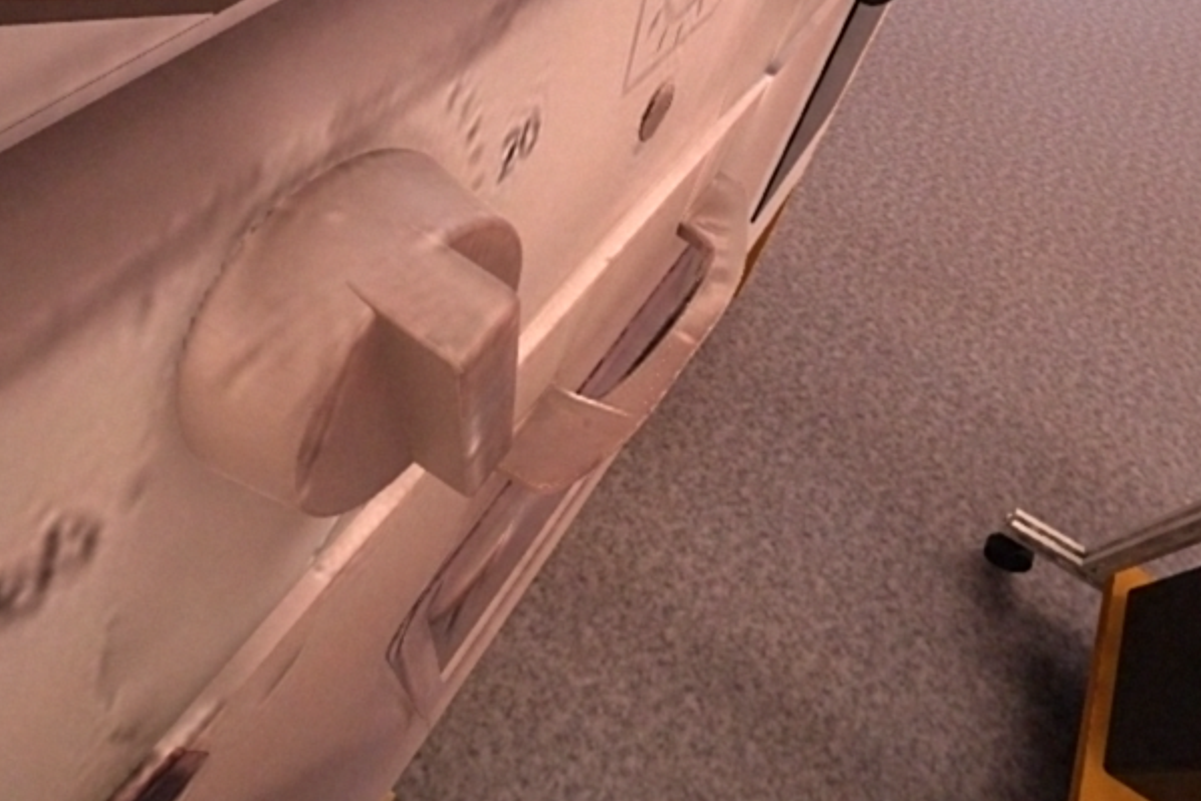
- the oven knob located at (x=400, y=356) measured width: 2.9 cm
- distance the toy oven door located at (x=244, y=747) to the oven knob located at (x=400, y=356): 10.0 cm
- estimated depth of the oven knob located at (x=400, y=356): 6.7 cm
